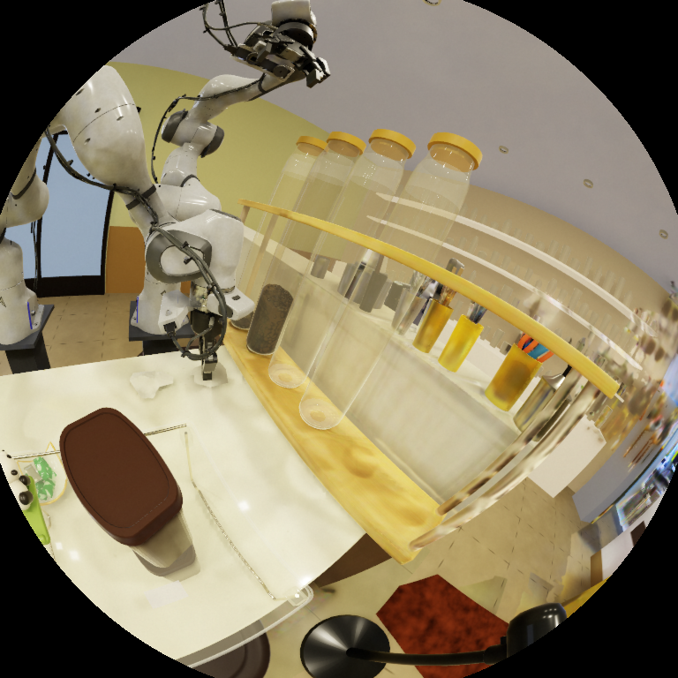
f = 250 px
how far away is the wooden jar rack at (x=385, y=498) from the camera in this shot
[cm] Format: JSON -> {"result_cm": 37.7}
Where along the depth axis is the surface at (x=174, y=159), counting from the camera? [cm] Format: JSON -> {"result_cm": 46.2}
Quick one: depth of the empty glass tube jar at (x=330, y=262)? [cm] Format: JSON -> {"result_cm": 43.1}
From this vantage point, how far off is the standing fan at (x=352, y=620)? [cm] Format: JSON -> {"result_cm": 64.8}
Estimate how far from the lens the surface at (x=165, y=472) is. [cm] Format: JSON -> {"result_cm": 11.1}
